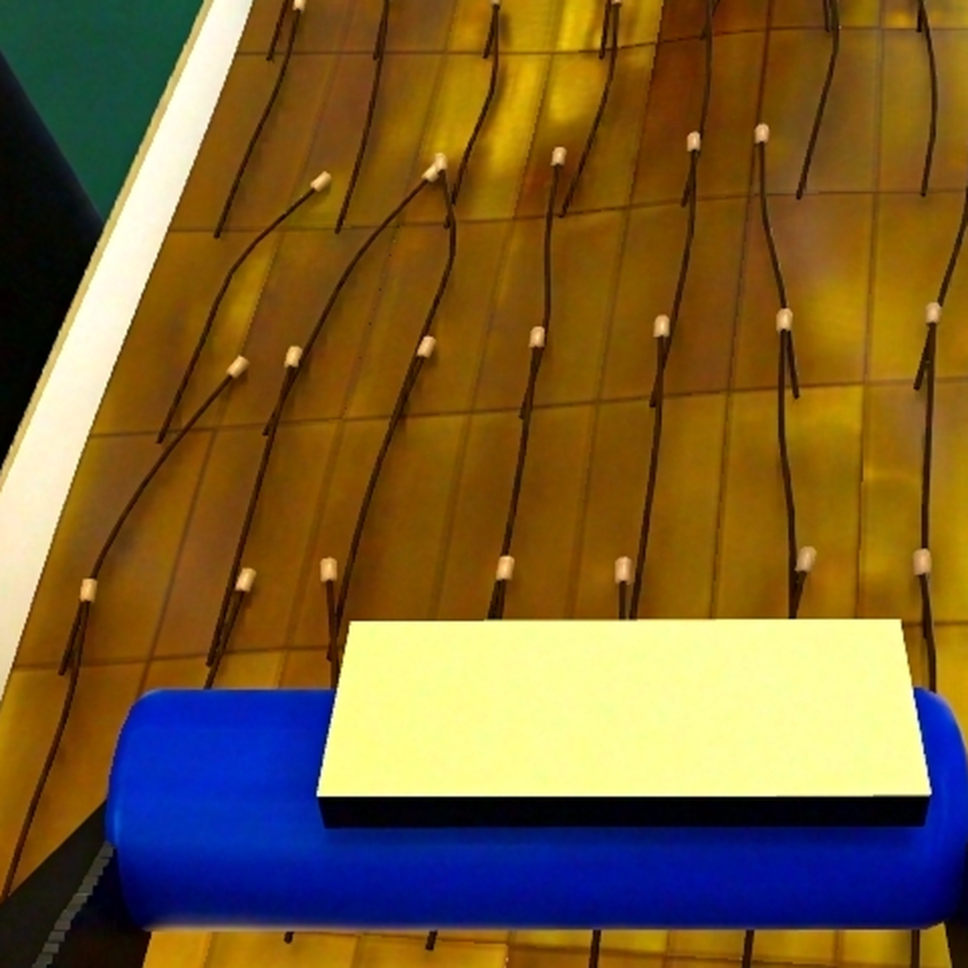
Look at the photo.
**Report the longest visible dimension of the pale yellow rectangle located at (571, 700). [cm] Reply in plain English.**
The length of the pale yellow rectangle located at (571, 700) is about 4.4 cm.

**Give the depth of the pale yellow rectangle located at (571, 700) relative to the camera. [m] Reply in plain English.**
Relative to the camera, the pale yellow rectangle located at (571, 700) sits at a depth of 0.114 m.

